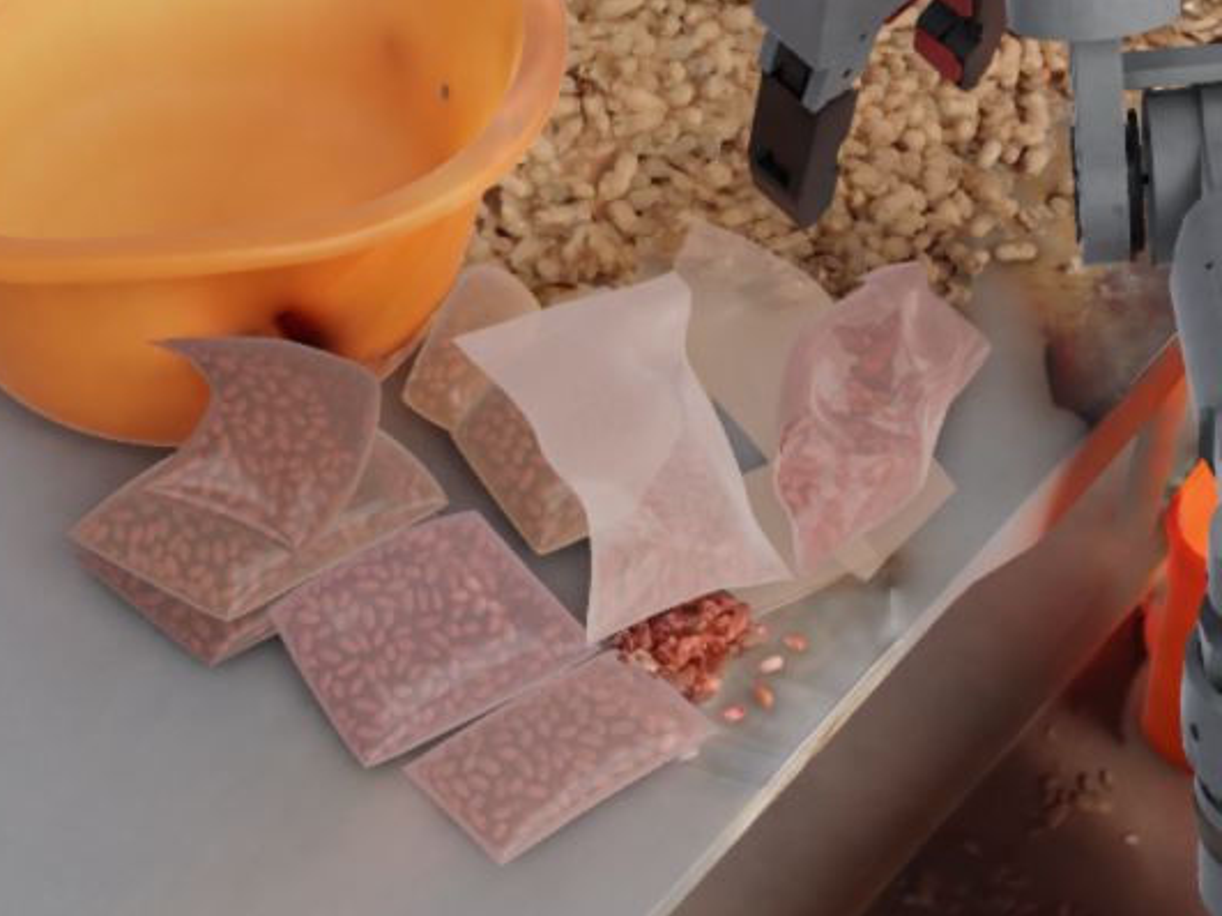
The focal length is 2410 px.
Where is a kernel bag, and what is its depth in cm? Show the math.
Location: (406, 636)
Endpoints: (312, 690), (533, 573)
Span in pixels = sqrt((533 - 312)**2 + (690 - 573)**2) = 250 px
Real span ~ 15.1 cm
Distance from the camera = focal length * real span / span in pixels = 2410 * 15.1 / 250 = 145.6 cm
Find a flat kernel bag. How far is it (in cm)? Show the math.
Location: (484, 774)
Endpoints: (451, 816), (667, 683)
Span in pixels = sqrt((667 - 451)**2 + (816 - 683)**2) = 254 px
Real span ~ 15.2 cm
Distance from the camera = focal length * real span / span in pixels = 2410 * 15.2 / 254 = 144.2 cm
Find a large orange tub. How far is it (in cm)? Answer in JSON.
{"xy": [127, 153], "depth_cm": 178.7}
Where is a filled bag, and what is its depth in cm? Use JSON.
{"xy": [281, 463], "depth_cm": 143.2}
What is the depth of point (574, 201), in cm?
169.8
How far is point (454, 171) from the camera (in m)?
1.434
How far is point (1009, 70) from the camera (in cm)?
177.8
